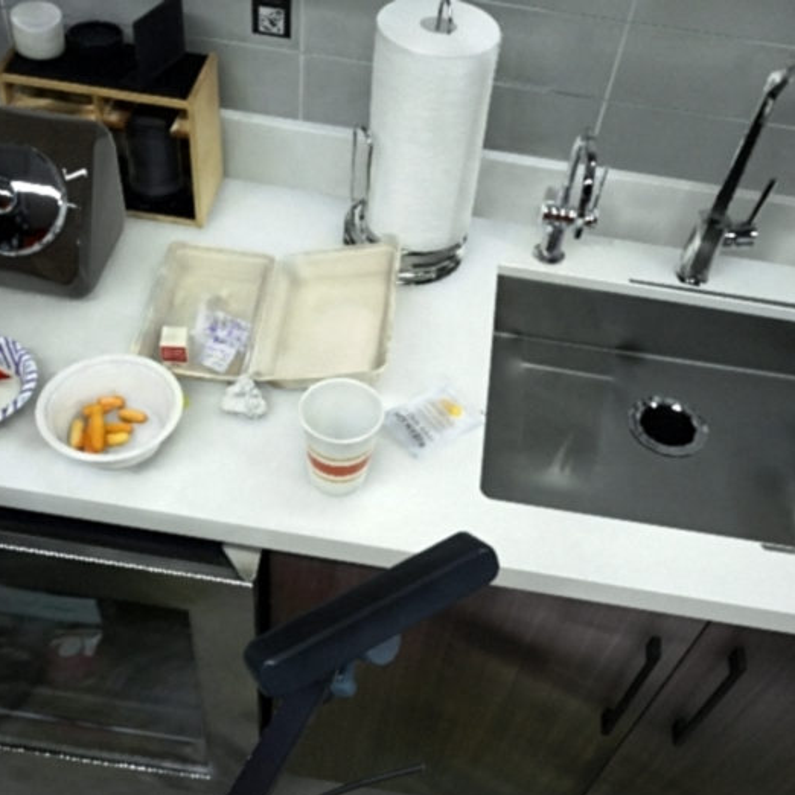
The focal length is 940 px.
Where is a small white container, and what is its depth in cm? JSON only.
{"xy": [26, 23], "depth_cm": 117.2}
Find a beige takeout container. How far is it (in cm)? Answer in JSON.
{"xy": [319, 300], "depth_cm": 123.5}
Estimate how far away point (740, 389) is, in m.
1.396
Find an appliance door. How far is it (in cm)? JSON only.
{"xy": [57, 600], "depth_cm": 112.9}
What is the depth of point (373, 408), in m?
1.008
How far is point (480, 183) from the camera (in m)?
1.349
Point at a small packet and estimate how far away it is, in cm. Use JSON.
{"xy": [439, 407], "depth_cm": 114.2}
